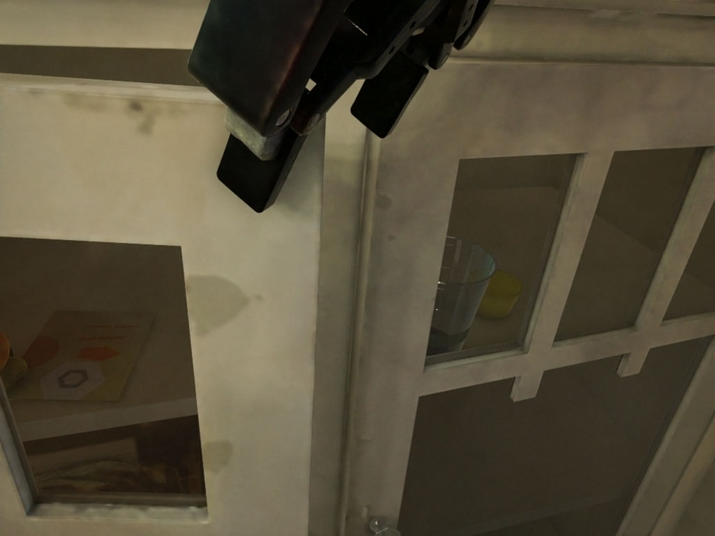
What's the camera's distance to the surface at (332, 303)?
A: 41.8cm
B: 12.7cm
C: 7.0cm
D: 23.0cm
=> A
Quick one: the surface at (389, 329) nearer the lens than the surface at (174, 225)?
A: No
B: Yes
=> A
Estimate the camera's range to the surface at (348, 328).
A: 30.1cm
B: 43.4cm
=> B
